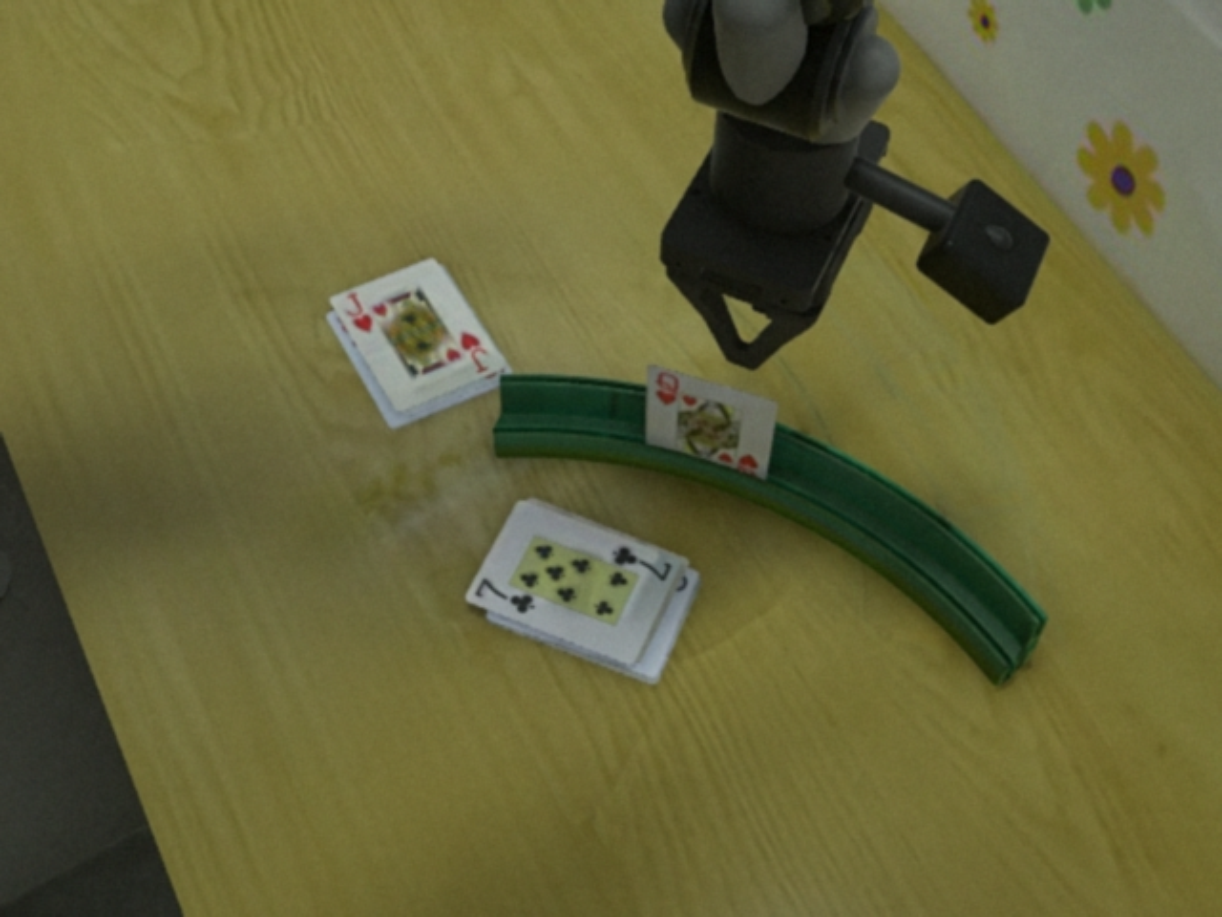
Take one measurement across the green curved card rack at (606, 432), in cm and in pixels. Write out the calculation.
Physical span ≈ 28.5 cm
Edge pixels: (500, 376), (1045, 626)
Span in the image = √((1045 − 500)² + (626 − 376)²) = 600 px
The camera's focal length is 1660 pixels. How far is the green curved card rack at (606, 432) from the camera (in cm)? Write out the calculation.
Depth = focal length × physical span ÷ span in the image = 1660 × 28.5 ÷ 600 = 78.8 cm
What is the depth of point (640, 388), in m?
0.822
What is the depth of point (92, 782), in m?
1.523
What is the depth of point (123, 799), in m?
1.515
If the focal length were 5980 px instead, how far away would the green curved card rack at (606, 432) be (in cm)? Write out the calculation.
Depth = focal length × physical span ÷ span in the image = 5980 × 28.5 ÷ 600 = 284.1 cm
